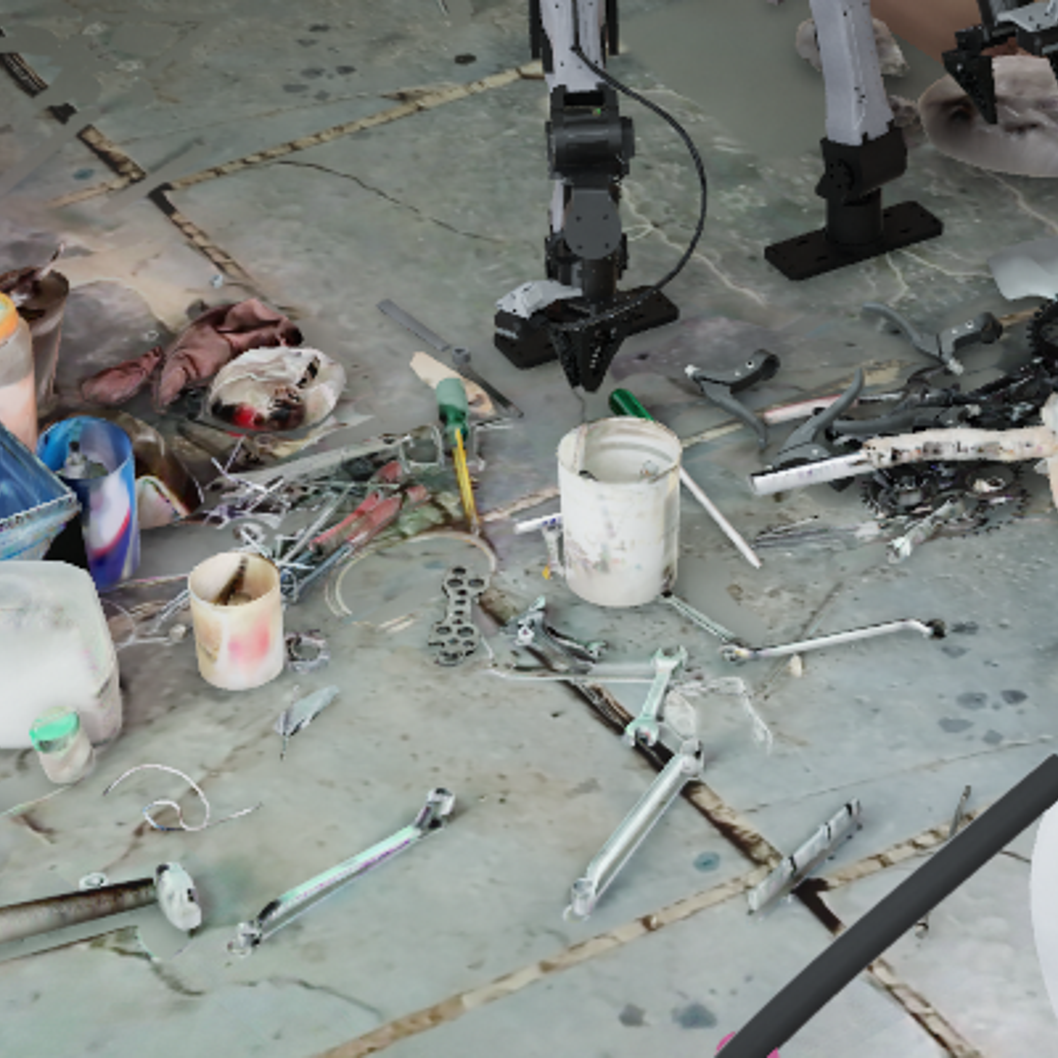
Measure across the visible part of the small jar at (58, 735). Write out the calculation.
True size ≈ 7.3 cm
Edges: (46, 709), (78, 779)
Apparent size = √((78 − 46)² + (779 − 709)²) = 77 px
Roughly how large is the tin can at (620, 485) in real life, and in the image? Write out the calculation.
True size ≈ 18.8 cm
Edges: (620, 415), (620, 605)
Apparent size = 605 − 415 = 190 px
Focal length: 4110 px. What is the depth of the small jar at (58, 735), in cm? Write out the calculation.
Distance from the camera = focal length × true size / apparent size = 4110 × 7.3 / 77 = 389.6 cm
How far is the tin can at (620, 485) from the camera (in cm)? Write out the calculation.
Distance from the camera = focal length × true size / apparent size = 4110 × 18.8 / 190 = 406.7 cm
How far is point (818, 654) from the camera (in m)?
3.973
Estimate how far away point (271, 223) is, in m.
4.705
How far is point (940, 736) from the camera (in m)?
3.858
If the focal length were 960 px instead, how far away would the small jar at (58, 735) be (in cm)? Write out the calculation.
Distance from the camera = focal length × true size / apparent size = 960 × 7.3 / 77 = 91.0 cm
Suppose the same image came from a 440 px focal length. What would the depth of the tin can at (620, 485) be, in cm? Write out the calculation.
Distance from the camera = focal length × true size / apparent size = 440 × 18.8 / 190 = 43.5 cm
